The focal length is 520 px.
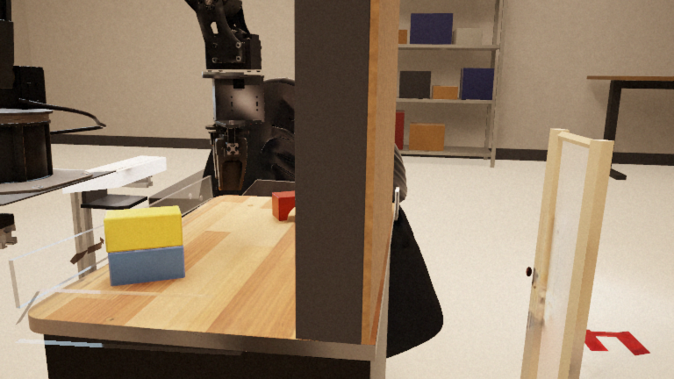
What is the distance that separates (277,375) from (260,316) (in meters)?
0.045

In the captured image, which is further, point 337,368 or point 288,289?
point 288,289

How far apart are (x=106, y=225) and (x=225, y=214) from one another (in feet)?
0.788

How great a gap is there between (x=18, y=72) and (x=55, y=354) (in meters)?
0.336

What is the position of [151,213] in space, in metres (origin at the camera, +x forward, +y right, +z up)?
(0.431, -0.154, -0.020)

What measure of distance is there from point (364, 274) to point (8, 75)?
0.457 meters

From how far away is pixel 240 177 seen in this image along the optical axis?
0.493 meters

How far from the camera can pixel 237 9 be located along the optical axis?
49.4 centimetres

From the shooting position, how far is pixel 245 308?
392mm

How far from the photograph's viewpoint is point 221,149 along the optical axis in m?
0.476

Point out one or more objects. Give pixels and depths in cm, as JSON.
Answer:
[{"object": "blue block", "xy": [152, 269], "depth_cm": 43.5}, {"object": "red wooden arch block", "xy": [279, 201], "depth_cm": 61.3}, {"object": "yellow block", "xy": [119, 225], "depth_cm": 41.8}]

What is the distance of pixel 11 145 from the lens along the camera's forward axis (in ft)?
1.747

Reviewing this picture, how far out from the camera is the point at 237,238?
55.8 cm

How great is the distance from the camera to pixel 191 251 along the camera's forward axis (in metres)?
0.515

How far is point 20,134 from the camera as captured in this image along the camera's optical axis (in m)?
0.533

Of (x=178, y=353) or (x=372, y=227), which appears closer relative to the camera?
(x=372, y=227)

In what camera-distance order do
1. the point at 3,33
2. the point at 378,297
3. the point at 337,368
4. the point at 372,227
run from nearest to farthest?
1. the point at 372,227
2. the point at 337,368
3. the point at 378,297
4. the point at 3,33

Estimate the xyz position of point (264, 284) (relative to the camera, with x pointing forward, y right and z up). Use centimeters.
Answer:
(43.6, -6.1, -8.0)
